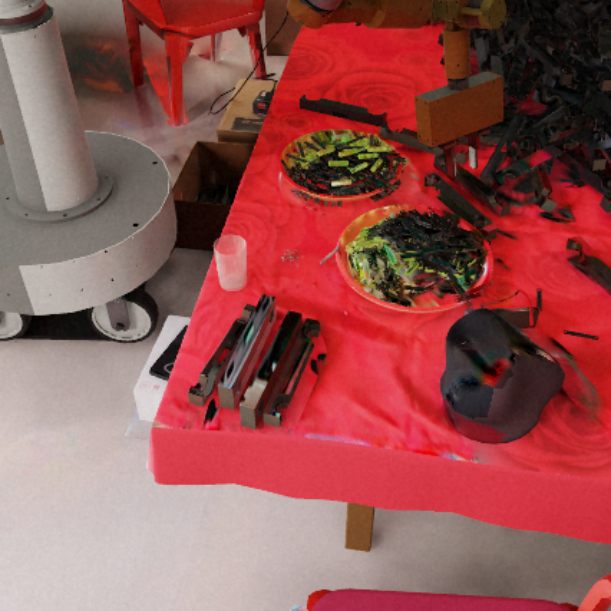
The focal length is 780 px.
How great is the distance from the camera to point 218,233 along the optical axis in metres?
2.135

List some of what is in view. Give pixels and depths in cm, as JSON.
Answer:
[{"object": "round dish", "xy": [375, 251], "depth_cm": 133.9}, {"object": "long dark rectangular bar", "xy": [263, 390], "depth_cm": 109.9}, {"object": "long black plastic housing", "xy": [339, 109], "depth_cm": 171.4}]

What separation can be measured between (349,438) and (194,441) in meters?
0.221

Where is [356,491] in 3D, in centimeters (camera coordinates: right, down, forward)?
(7.4, 27.0, 114.6)

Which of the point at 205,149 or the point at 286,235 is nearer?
the point at 286,235

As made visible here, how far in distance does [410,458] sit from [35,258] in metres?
0.960

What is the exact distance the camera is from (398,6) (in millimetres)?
1117

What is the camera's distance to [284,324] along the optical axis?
1193 mm

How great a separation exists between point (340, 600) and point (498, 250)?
0.655 meters

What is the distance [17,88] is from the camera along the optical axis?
1.551 meters

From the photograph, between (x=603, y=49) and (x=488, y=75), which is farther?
(x=603, y=49)

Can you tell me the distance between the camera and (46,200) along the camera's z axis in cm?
172.9

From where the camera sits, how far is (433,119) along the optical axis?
133.3 cm

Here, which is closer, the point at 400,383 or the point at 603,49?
the point at 400,383

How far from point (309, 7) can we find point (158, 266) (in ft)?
3.035

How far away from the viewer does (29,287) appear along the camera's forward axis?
1.669 meters

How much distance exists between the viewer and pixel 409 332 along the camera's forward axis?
1.247 metres

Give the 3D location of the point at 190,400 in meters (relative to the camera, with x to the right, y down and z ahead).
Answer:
(-0.168, 0.138, 1.139)
